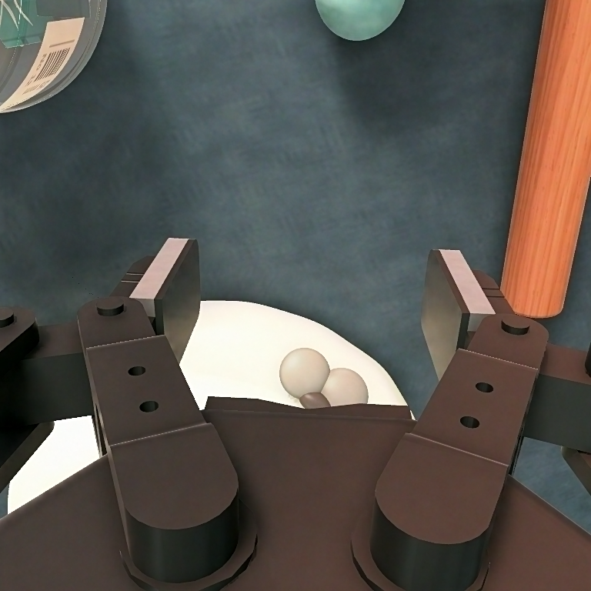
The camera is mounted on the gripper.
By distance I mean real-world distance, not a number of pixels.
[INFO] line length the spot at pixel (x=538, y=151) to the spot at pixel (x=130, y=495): 20.4 cm.
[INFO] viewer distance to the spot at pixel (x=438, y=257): 14.6 cm.
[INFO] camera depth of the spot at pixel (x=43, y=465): 26.5 cm.
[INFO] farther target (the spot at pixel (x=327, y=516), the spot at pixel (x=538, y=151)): The spot at pixel (x=538, y=151).
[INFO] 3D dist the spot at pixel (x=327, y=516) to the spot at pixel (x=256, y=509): 0.8 cm.
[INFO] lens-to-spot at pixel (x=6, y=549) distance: 6.7 cm.
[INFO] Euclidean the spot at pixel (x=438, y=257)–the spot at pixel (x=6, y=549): 10.9 cm.
